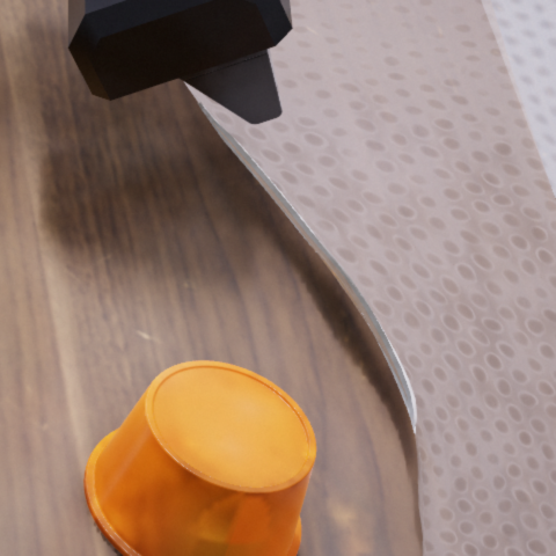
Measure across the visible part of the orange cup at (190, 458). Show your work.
Real size ~ 6.3 cm
Edge pixels: (89, 458), (314, 458)
Size in pixels = 314 - 89 = 225 px
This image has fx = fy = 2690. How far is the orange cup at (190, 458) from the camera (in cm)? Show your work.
Depth = focal length * real size / size in pixels = 2690 * 6.3 / 225 = 75.3 cm
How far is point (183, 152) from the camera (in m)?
0.851
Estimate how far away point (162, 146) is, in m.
0.850
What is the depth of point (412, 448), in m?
0.781
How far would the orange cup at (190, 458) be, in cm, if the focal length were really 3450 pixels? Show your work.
Depth = focal length * real size / size in pixels = 3450 * 6.3 / 225 = 96.6 cm
